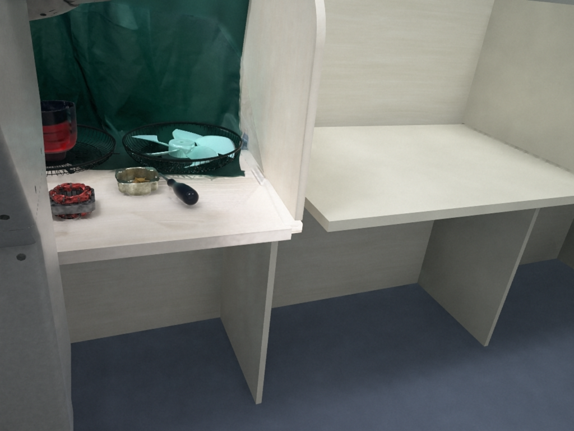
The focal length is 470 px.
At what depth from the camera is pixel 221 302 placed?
68.69 inches

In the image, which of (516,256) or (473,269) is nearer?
(516,256)

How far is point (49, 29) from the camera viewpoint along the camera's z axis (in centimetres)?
111.1

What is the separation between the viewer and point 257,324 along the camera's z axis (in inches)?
53.34

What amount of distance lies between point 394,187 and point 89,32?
0.829 m

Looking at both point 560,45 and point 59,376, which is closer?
point 59,376

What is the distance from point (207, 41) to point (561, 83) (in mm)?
1052

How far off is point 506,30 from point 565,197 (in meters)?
0.671

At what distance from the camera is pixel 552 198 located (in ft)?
3.962

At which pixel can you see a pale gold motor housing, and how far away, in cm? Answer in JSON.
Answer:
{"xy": [122, 177], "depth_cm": 101.1}

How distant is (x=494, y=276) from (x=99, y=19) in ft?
4.960

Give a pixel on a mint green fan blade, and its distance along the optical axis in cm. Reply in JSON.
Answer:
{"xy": [222, 145], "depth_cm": 122.7}

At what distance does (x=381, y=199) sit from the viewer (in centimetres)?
108.9

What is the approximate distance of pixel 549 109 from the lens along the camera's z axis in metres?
1.452

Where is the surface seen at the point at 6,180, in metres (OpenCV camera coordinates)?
(-0.197, -0.025, 0.329)

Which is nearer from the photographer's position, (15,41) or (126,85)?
(15,41)

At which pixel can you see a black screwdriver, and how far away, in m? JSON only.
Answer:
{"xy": [179, 188], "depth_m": 0.961}

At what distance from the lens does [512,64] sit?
156.4 centimetres

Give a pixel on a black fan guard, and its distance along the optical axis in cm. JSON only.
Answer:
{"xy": [178, 160], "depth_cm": 105.0}

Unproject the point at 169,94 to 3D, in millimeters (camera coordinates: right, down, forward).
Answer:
(-316, -327, 1263)

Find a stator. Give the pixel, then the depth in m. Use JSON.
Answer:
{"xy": [77, 206], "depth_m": 0.854}

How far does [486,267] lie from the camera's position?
1.743 metres
